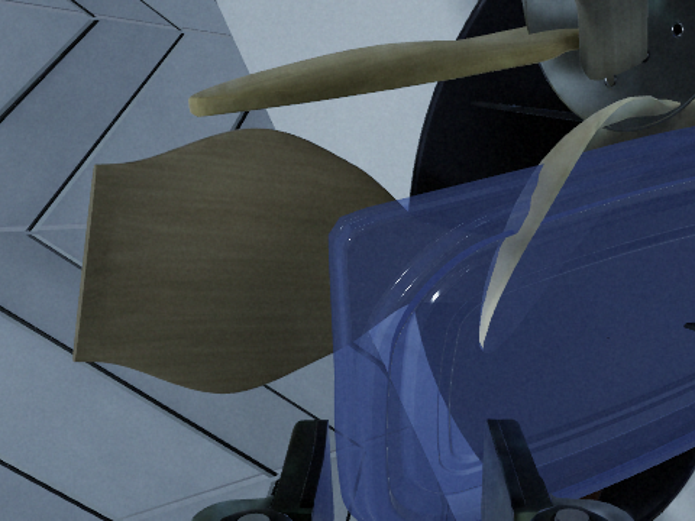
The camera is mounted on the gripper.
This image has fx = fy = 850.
At what distance from the camera does pixel (419, 83) appear?
150 millimeters
Which of the wooden turner at pixel (215, 259) and the pale wooden spoon at pixel (390, 70) is at the greater distance from the camera?
the wooden turner
What's the distance from my viewpoint to pixel (451, 55)?
157 millimeters
